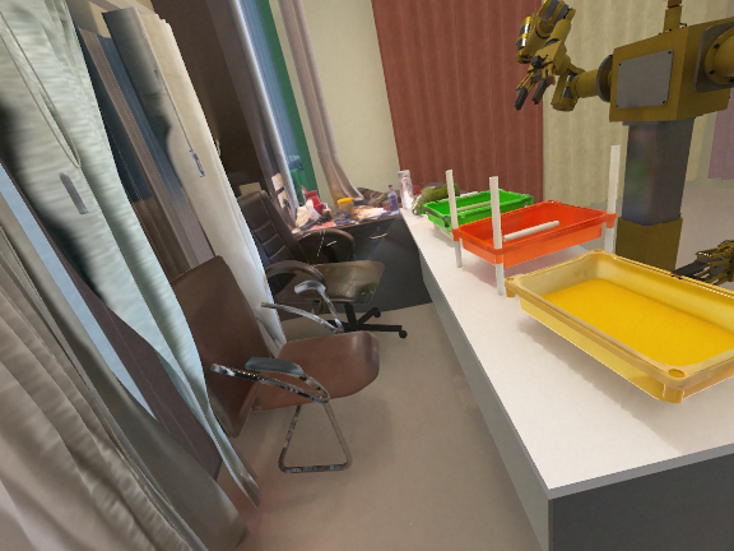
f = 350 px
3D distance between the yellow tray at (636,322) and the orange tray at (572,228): 15.7 inches.
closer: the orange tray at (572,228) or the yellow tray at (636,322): The yellow tray.
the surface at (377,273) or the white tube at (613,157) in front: The white tube at (613,157).
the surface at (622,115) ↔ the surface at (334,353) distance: 56.9 inches.
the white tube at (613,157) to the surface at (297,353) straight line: 52.9 inches.
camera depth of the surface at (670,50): 38.8 inches.
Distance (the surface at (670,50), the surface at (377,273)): 60.9 inches.
